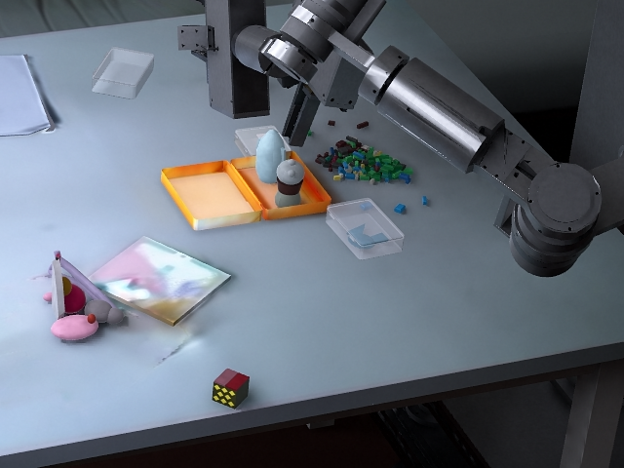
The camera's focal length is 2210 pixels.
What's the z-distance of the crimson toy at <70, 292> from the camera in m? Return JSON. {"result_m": 2.57}
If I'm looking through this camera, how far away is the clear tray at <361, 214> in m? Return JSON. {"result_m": 2.77}
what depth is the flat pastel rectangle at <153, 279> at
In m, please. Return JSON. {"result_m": 2.64}
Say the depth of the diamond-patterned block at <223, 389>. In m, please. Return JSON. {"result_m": 2.45}
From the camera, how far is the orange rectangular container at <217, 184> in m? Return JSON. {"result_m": 2.85}
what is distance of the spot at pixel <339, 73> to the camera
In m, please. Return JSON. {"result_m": 2.80}
